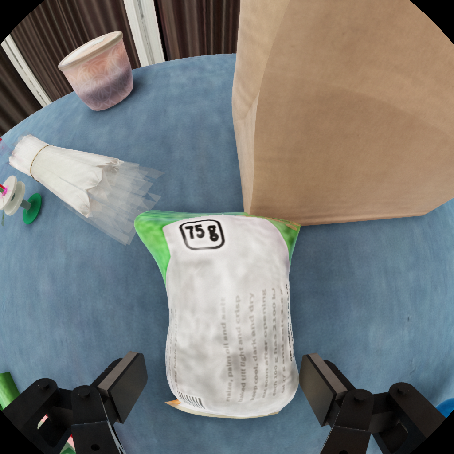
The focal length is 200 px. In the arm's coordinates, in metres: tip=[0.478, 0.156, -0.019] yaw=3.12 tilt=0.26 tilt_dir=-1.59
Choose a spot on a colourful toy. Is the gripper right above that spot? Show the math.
Colourful toy: pixel (20, 193)
Spot straight below the gripper: (223, 354)
Offset right in the image ≈ -0.202 m
Offset up in the image ≈ 0.113 m
Image right, in the arm's axes = (cos(yaw), sin(yaw)) = (cos(3.12), sin(3.12)) = (-1.000, 0.022)
Image up, in the arm's axes = (-sin(yaw), cos(yaw)) = (-0.022, -1.000)
Move = offset right * image right + offset up * image up = -0.202 * (-1.000, 0.022) + 0.113 * (-0.022, -1.000) = (0.200, -0.117) m
Target = tip + move = (0.478, 0.156) + (0.200, -0.117) = (0.678, 0.039) m
Distance to move = sqrt(0.200^2 + (-0.117)^2) = 0.232 m
Lined up (within 0.02 m)? 0.232 >= 0.02, so no
